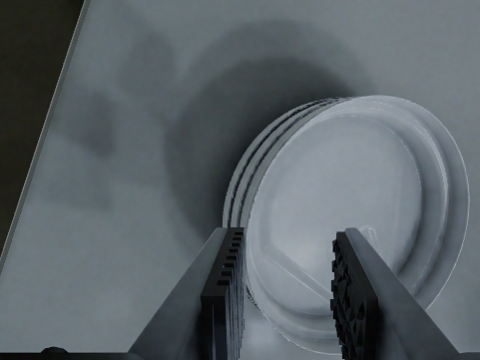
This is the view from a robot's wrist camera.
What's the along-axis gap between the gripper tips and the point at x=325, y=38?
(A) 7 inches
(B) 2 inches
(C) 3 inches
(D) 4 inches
(C)
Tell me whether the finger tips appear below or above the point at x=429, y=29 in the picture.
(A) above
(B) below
(B)
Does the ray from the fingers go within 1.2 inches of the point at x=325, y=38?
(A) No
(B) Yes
(A)
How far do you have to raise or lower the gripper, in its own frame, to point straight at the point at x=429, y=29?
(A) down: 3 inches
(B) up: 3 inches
(B)
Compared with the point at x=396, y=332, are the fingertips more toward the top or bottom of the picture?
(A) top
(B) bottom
(A)
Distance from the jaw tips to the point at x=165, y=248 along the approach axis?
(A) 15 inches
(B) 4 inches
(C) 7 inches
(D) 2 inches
(D)
